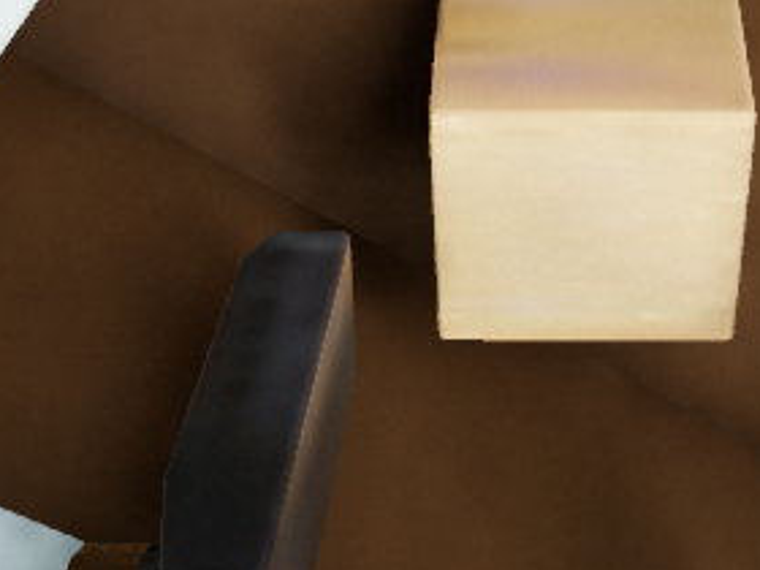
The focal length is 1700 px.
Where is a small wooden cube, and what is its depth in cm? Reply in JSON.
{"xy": [631, 207], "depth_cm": 15.8}
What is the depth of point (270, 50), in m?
0.18
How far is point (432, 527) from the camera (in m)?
0.18
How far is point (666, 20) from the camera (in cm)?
16.2
